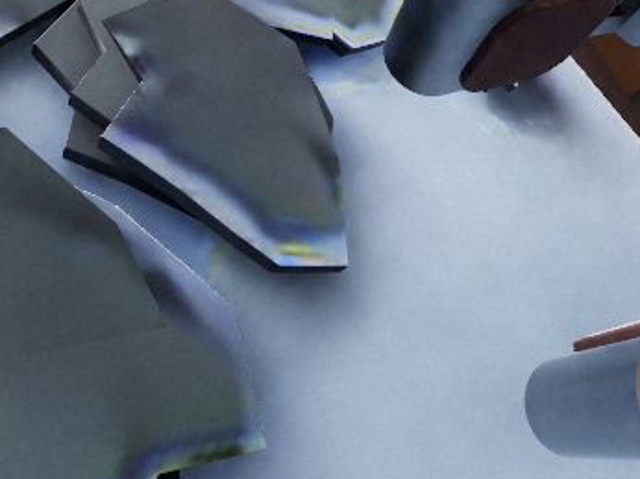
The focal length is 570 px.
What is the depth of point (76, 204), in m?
0.109
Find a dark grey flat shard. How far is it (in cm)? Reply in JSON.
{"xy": [269, 167], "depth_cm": 14.0}
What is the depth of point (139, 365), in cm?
10.3
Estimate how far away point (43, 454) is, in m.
0.086
